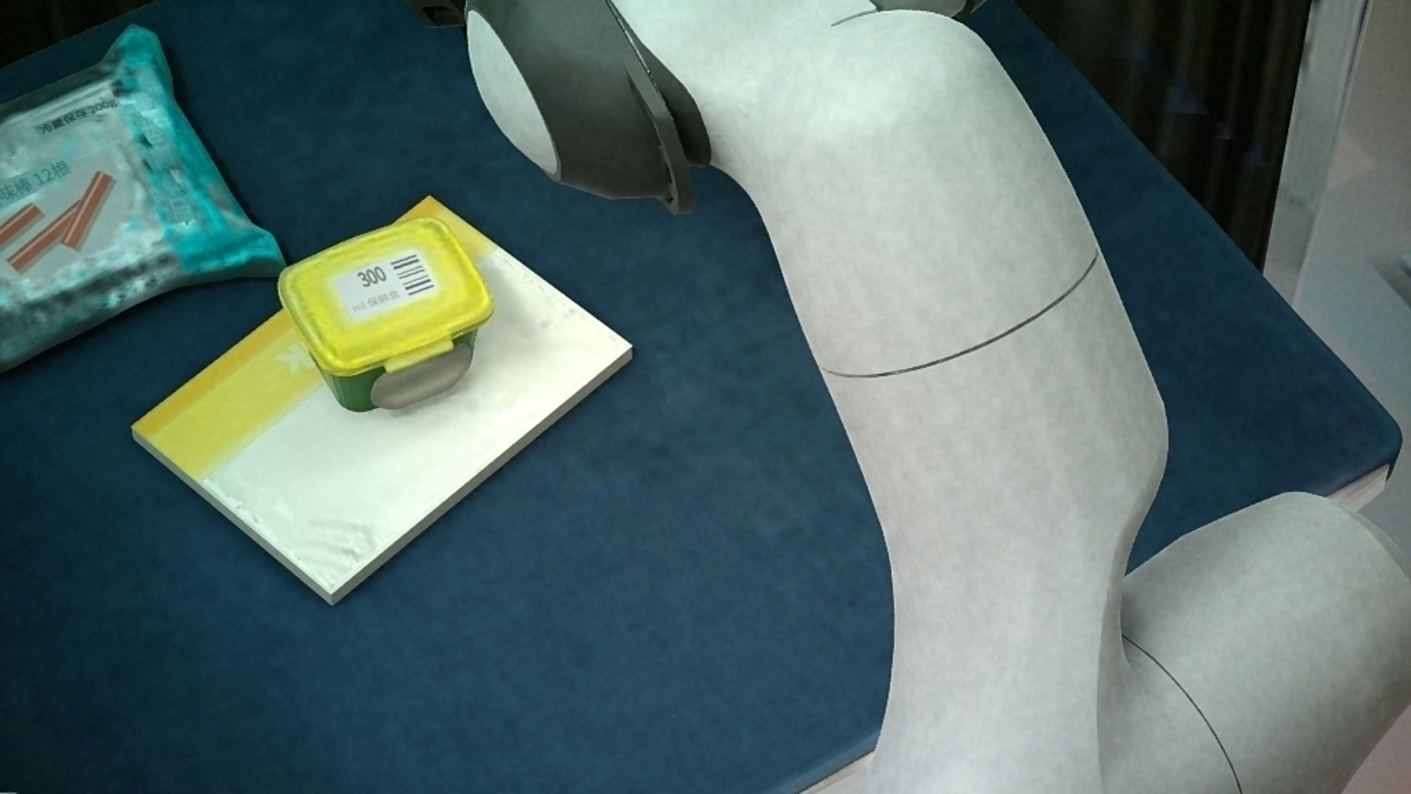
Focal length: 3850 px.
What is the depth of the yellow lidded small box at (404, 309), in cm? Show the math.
True span ≈ 9.5 cm
Edge pixels: (311, 356), (479, 273)
Apparent span = √((479 − 311)² + (356 − 273)²) = 187 px
Depth = focal length × true span ÷ apparent span = 3850 × 9.5 ÷ 187 = 195.6 cm
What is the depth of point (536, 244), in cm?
202.6
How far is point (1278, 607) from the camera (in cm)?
142.8
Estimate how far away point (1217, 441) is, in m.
1.957
